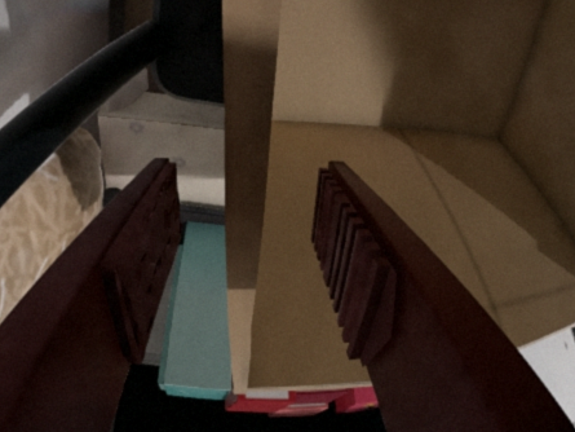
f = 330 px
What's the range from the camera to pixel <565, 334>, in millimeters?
Seen from the camera, pixel <565, 334> lies at a depth of 459 mm.
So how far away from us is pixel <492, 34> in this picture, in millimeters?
In this image, the depth of pixel <492, 34> is roughly 242 mm.
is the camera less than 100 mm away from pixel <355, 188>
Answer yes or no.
yes
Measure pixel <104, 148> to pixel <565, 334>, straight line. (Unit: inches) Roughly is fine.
The straight-line distance between pixel <104, 148> and pixel <565, 334> is 32 in.
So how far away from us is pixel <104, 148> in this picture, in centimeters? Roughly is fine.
From the viewpoint of this photo, pixel <104, 148> is 31 cm away.
